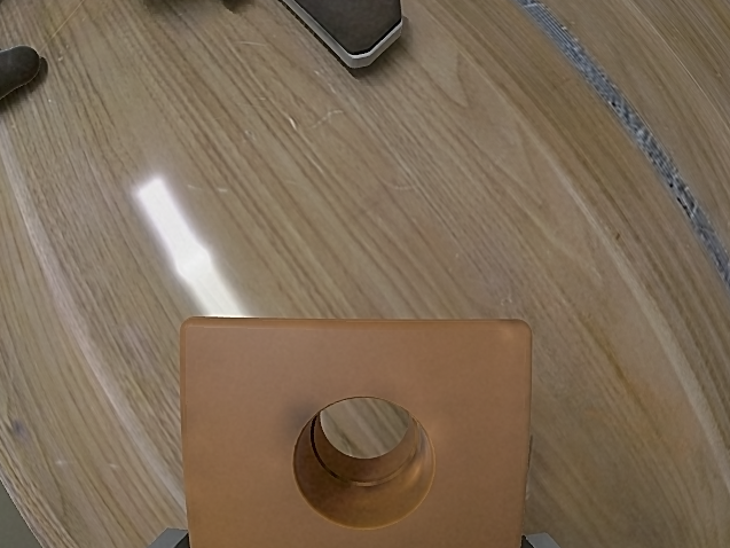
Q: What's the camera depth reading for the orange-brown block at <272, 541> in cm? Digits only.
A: 6.0
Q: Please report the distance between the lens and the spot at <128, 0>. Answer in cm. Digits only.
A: 25.3
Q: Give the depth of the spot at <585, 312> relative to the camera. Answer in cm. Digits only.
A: 24.1
